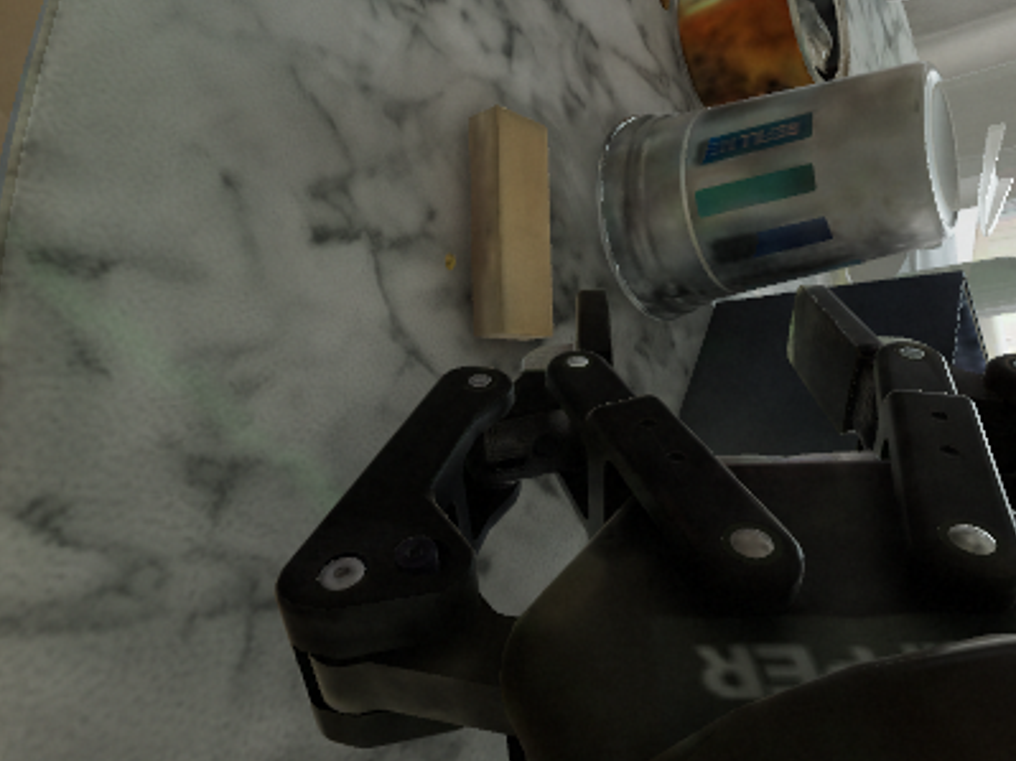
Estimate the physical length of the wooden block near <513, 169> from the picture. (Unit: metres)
0.077
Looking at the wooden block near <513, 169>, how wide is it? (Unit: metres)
0.028
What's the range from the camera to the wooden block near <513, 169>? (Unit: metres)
0.217
